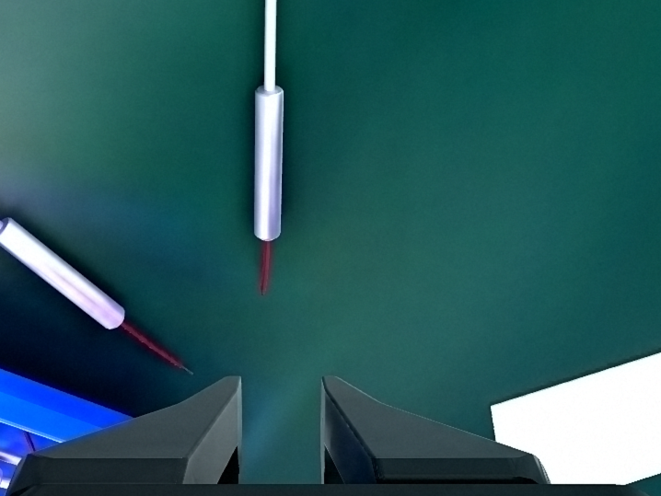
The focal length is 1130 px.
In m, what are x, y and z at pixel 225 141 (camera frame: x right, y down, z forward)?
(-0.023, -0.023, 0.245)

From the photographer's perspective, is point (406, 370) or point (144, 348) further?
point (406, 370)

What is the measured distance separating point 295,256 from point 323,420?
3.24 inches

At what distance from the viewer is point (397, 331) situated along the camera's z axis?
0.286 meters

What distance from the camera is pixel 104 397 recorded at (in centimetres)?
27.5

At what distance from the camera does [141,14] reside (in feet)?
0.738

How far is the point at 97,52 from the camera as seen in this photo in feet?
0.745

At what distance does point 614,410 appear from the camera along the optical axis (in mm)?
317

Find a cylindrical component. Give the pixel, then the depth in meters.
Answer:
(270, 209), 0.249 meters

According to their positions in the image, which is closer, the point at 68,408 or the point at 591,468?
the point at 68,408

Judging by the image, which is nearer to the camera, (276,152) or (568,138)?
(276,152)

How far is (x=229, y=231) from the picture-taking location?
0.845 feet

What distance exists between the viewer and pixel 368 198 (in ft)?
0.860

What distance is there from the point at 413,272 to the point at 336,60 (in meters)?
0.061

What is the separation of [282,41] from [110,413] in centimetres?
8.9

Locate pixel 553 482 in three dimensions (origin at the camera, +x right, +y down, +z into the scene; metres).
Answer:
(0.063, 0.067, 0.327)

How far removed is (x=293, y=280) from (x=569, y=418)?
0.095 metres

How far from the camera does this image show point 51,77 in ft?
0.747
